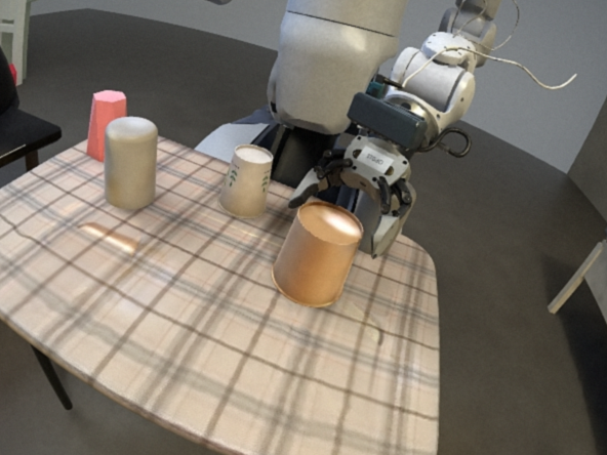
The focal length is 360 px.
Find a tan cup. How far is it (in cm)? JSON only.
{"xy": [326, 241], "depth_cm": 35.3}
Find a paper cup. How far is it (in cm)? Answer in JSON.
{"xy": [253, 175], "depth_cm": 46.5}
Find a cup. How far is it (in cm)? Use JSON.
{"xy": [135, 142], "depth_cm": 39.3}
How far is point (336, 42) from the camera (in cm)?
54.8
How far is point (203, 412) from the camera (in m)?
0.262
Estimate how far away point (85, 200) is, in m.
0.429
